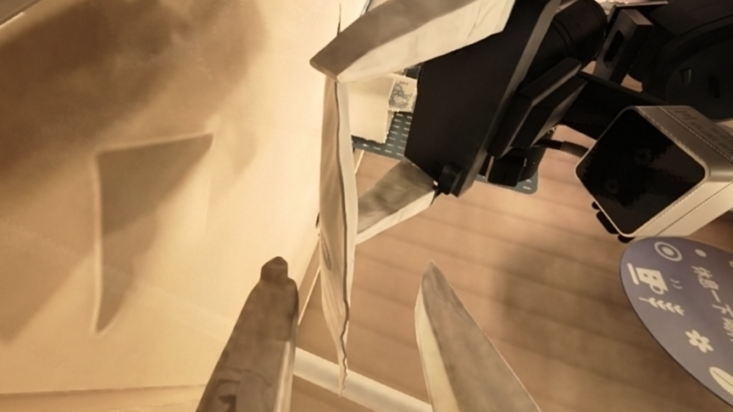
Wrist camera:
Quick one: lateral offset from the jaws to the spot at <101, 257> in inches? Centering the tool tip on the spot at <101, 257> calls for a sideways translation of 5.7in to the left.
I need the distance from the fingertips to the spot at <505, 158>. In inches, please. The distance separating the spot at <505, 158> from the fingertips is 7.1in.
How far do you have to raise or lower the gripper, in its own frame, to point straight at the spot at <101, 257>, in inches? The gripper's vertical error to the spot at <101, 257>, expressed in its own frame, is 2.4in down.
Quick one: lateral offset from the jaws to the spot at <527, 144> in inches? The sideways correction needed to align the end effector with the spot at <527, 144> is 3.6in to the right.
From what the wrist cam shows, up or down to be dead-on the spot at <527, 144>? To face the spot at <527, 144> head-on, the arm should shift in its camera frame up.
